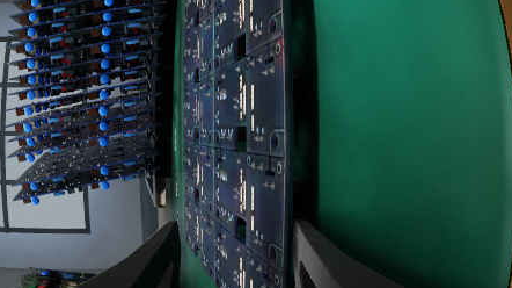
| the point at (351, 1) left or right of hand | right |
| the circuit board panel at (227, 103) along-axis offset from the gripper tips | 6.4 centimeters |
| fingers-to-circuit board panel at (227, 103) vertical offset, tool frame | up: 2.4 centimeters |
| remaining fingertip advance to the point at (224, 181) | 5.3 centimeters |
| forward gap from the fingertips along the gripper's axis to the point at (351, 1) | 0.9 centimeters |
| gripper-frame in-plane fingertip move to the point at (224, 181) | left: 0.6 centimeters, down: 1.3 centimeters |
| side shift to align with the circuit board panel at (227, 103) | left: 0.4 centimeters |
